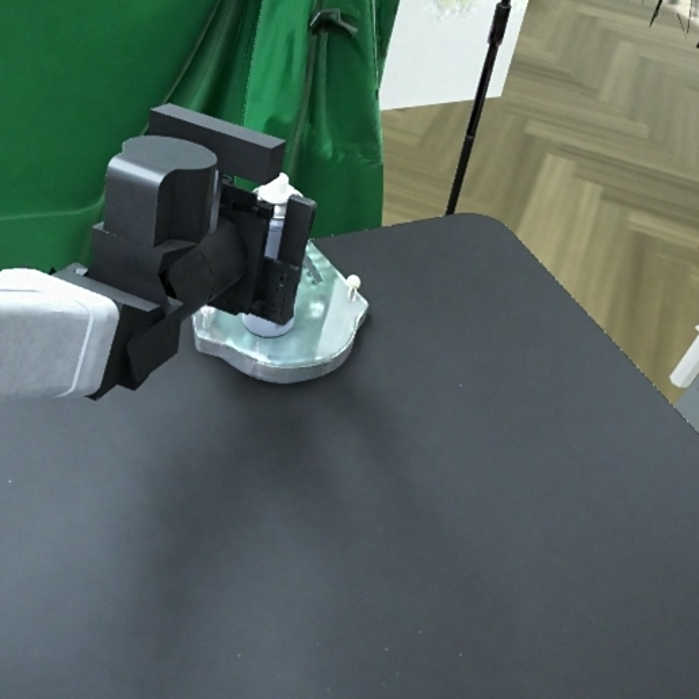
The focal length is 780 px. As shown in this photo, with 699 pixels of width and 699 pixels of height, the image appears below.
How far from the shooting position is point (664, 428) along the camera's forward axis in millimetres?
788

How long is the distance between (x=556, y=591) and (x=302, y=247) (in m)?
0.35

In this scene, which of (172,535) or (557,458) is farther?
(557,458)

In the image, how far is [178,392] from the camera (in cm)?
73.7

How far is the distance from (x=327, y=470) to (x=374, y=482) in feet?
0.14

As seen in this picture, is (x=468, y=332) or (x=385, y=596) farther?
(x=468, y=332)

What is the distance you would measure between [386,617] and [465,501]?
0.455 feet

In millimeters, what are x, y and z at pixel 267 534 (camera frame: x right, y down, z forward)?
(-68, 154, 637)

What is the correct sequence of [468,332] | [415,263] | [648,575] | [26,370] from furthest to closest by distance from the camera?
[415,263], [468,332], [648,575], [26,370]

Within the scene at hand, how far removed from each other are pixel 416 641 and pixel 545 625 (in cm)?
10.7

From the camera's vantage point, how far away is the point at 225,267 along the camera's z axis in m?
0.55

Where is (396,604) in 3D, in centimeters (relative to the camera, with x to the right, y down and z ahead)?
(3.7, 20.3, 60.7)

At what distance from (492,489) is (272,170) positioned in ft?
1.16

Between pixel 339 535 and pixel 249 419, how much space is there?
0.15 meters

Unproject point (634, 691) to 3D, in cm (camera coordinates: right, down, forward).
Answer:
(21.6, 25.9, 58.3)

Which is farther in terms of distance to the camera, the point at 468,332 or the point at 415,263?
the point at 415,263

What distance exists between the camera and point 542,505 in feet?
2.29

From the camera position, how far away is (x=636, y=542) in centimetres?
68.3

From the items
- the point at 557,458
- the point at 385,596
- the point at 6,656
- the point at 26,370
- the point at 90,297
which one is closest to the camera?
the point at 26,370

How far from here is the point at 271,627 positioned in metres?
0.58

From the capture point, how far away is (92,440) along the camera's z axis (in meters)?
0.68

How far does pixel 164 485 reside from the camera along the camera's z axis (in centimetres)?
65.8

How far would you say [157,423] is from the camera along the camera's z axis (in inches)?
27.81
